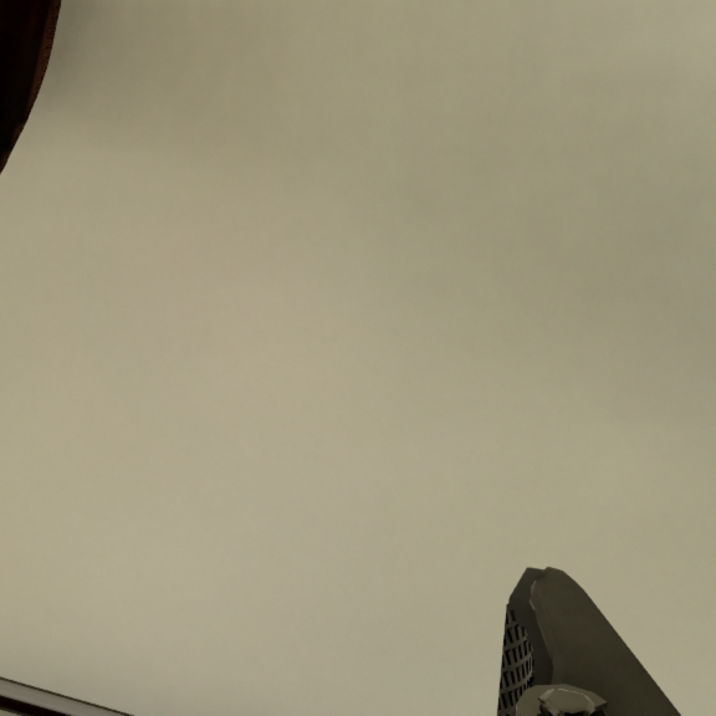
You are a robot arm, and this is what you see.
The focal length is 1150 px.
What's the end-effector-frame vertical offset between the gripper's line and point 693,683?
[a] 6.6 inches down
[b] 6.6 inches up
a
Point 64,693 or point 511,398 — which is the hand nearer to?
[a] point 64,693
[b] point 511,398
b
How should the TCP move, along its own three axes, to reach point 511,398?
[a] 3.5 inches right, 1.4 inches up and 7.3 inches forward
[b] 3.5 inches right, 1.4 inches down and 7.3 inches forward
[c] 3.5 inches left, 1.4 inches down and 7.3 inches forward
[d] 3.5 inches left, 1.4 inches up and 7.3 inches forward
b
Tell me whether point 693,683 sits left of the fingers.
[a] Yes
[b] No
b
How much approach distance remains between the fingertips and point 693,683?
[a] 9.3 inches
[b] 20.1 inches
a
